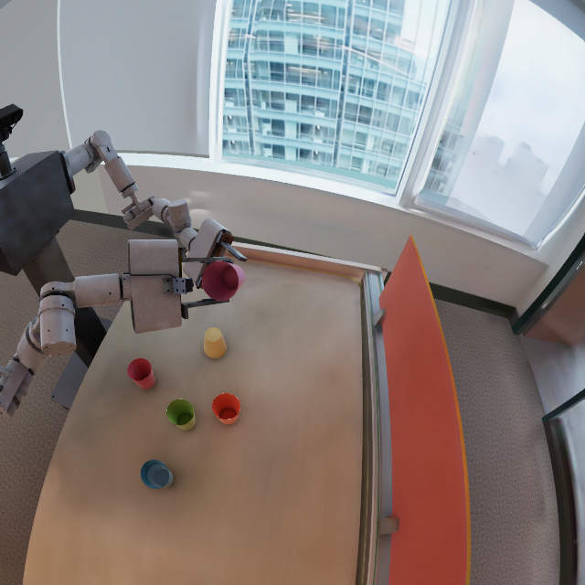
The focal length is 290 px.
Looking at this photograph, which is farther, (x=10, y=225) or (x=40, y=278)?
(x=40, y=278)

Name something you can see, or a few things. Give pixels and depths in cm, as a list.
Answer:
- purple plastic cup [215,282]: 57.9 cm
- green plastic cup [185,416]: 72.9 cm
- orange-red plastic cup [230,407]: 76.9 cm
- blue plastic cup [161,475]: 56.5 cm
- pinkish-red plastic cup [145,374]: 79.3 cm
- yellow plastic cup [213,347]: 84.4 cm

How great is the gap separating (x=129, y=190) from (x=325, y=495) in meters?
1.145

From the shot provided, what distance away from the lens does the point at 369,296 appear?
1094 mm

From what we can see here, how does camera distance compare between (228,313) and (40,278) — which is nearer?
(40,278)

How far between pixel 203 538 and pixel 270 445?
0.326 m

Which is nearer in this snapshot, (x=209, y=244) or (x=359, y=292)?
(x=209, y=244)

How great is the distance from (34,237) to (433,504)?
1.166 meters

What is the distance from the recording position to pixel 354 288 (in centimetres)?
118.6

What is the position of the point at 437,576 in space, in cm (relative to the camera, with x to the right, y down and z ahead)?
(26.1, 51.2, 28.4)

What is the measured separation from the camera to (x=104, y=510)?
0.486m

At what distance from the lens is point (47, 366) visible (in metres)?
1.382

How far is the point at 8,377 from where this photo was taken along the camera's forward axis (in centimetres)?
35.7

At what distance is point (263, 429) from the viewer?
744 mm

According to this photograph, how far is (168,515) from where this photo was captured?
52.7cm

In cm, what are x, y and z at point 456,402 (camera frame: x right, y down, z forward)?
(31.2, 20.9, 45.6)

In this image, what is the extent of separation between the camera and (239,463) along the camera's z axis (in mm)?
664

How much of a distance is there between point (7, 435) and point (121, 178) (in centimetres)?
175.7
